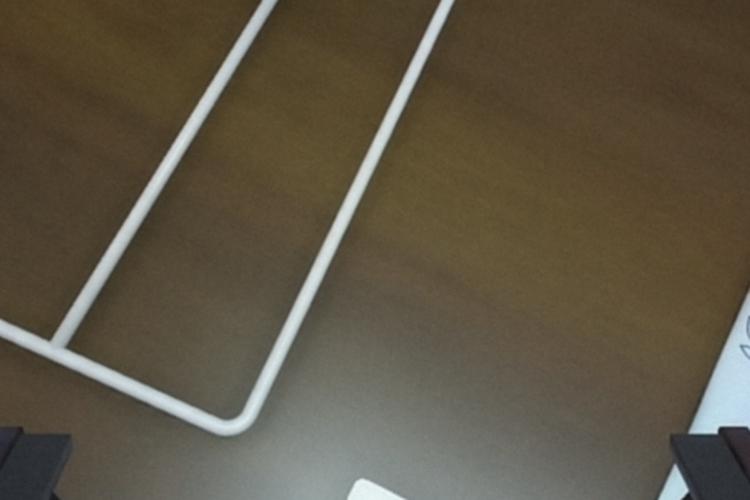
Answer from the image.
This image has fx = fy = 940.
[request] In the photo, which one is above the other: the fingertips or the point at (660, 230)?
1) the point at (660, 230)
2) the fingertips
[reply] 1
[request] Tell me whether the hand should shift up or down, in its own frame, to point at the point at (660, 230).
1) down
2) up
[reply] 1
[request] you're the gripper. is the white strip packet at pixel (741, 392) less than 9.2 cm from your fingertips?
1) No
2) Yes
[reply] 1
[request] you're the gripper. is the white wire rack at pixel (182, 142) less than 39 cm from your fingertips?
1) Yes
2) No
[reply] 1
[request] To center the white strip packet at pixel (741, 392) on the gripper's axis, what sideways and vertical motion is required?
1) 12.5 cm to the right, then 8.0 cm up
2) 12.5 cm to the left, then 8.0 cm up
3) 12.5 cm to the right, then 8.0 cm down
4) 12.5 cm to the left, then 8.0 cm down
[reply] 3
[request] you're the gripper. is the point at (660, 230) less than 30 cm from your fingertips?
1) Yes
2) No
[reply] 1
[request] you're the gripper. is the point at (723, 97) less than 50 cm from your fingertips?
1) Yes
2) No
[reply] 1
